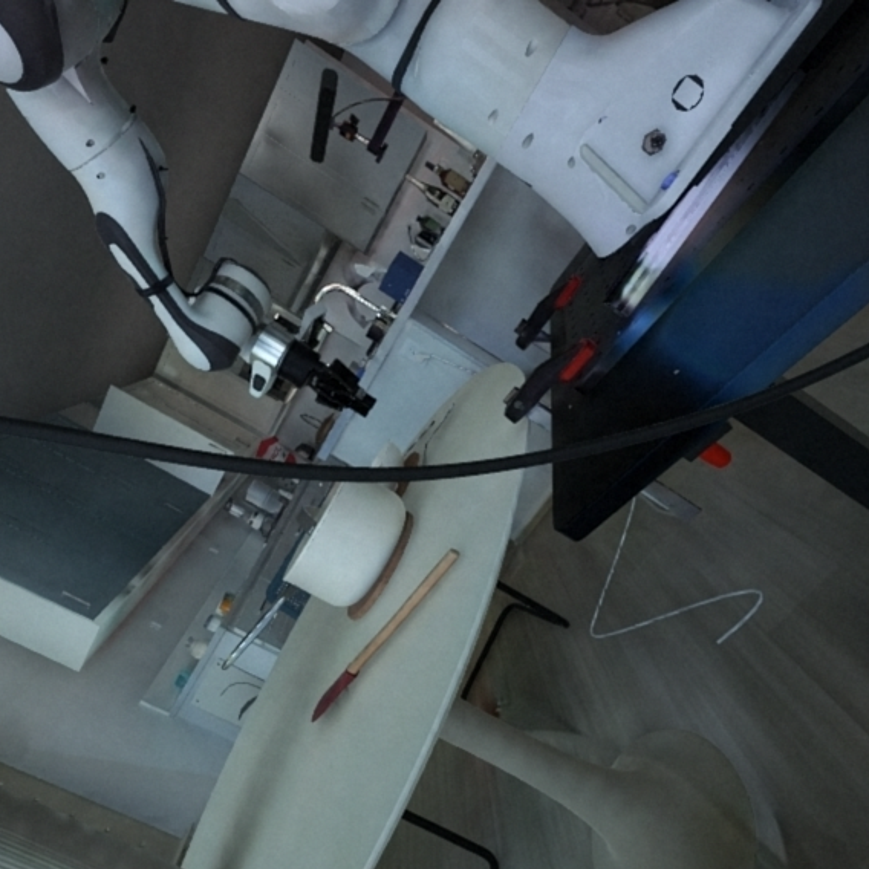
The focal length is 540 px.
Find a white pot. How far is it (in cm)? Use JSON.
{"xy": [329, 568], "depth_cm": 73.7}
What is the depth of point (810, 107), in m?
0.366
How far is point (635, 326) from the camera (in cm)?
44.4
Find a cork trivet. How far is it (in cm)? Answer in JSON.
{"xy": [398, 551], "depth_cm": 75.3}
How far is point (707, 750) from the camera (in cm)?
102.6
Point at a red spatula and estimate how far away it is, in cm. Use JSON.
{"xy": [343, 683], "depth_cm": 63.1}
